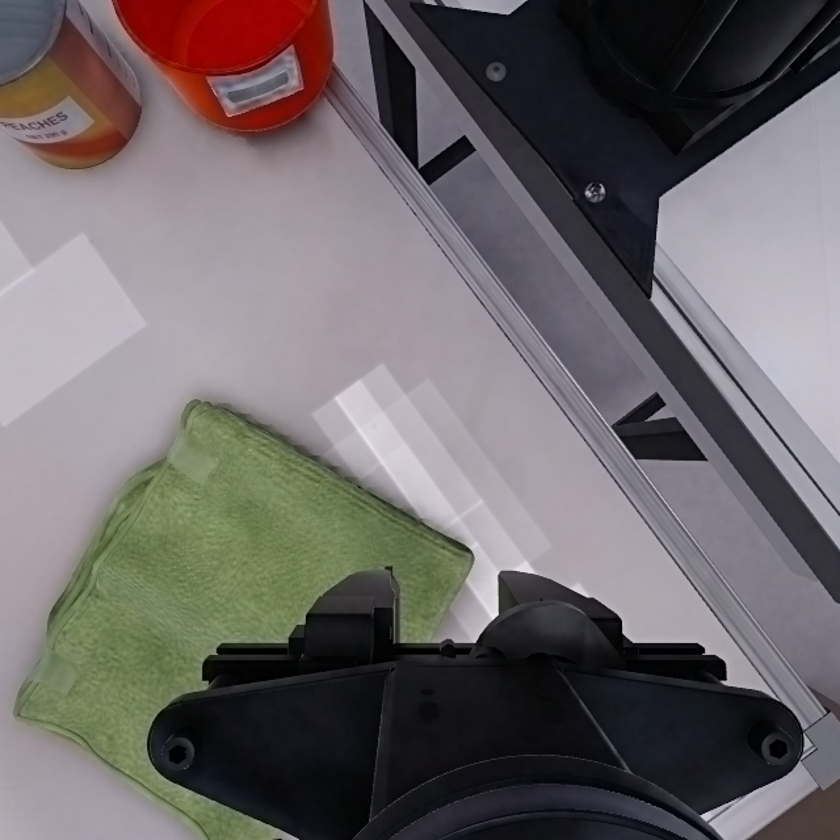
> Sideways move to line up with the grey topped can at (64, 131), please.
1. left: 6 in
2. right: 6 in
1
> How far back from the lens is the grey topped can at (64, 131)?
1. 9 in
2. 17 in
1
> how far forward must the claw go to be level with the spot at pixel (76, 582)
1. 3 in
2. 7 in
1
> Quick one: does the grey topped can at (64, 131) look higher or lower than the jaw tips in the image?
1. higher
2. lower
1
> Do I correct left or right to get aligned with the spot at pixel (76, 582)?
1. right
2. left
2
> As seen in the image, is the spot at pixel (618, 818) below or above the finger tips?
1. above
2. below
2
